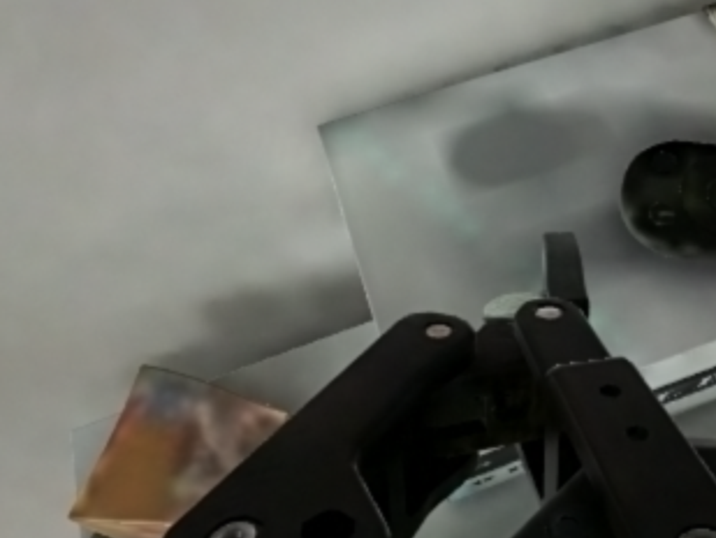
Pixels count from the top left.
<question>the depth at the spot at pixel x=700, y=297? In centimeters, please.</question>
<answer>Around 20.3 centimeters.</answer>
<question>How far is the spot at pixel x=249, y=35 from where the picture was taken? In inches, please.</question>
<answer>Around 8.5 inches.</answer>
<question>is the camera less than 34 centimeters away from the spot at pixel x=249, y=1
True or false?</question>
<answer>True.</answer>
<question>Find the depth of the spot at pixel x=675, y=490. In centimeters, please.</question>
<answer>Around 7.2 centimeters.</answer>
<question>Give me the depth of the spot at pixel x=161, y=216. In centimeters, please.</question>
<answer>Around 27.8 centimeters.</answer>
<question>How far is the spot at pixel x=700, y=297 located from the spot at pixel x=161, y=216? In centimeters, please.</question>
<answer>Around 18.7 centimeters.</answer>
